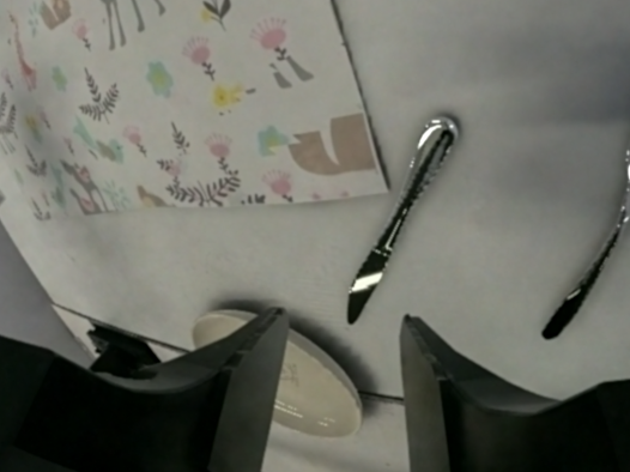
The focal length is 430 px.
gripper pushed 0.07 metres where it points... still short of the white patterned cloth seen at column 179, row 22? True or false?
True
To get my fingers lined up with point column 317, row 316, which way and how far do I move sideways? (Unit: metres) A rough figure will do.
0.03 metres left
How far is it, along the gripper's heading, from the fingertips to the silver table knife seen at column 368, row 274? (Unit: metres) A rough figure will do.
About 0.10 metres
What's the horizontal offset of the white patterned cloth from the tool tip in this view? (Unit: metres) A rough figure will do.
0.11 metres left
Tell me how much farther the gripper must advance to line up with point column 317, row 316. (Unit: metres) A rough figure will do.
About 0.11 metres
